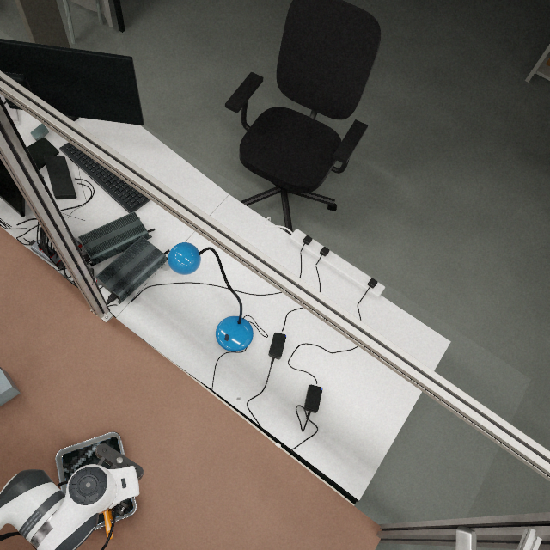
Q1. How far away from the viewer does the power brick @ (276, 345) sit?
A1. 184 cm

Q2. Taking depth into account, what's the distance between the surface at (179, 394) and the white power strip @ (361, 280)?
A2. 81 cm

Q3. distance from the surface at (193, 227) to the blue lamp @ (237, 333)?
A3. 115 cm

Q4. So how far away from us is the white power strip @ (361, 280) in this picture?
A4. 200 cm

